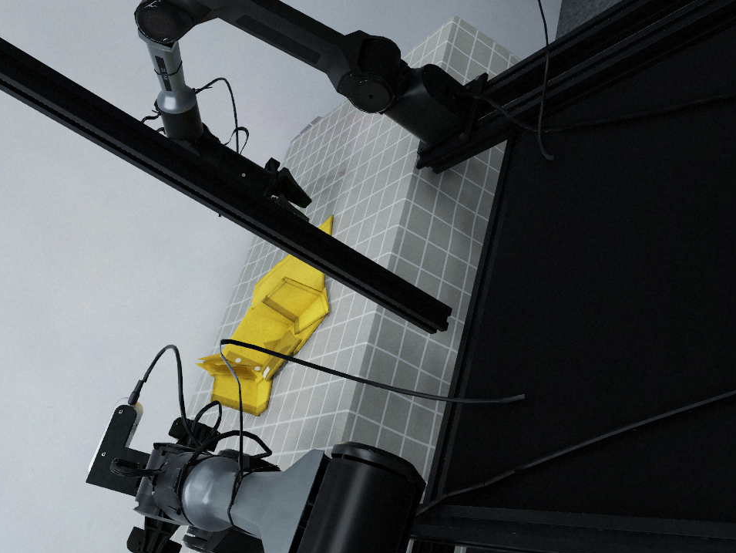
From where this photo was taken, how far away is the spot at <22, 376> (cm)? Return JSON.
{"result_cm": 121.5}
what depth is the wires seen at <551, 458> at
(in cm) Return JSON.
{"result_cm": 62.1}
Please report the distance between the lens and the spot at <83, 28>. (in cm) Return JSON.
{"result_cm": 143.4}
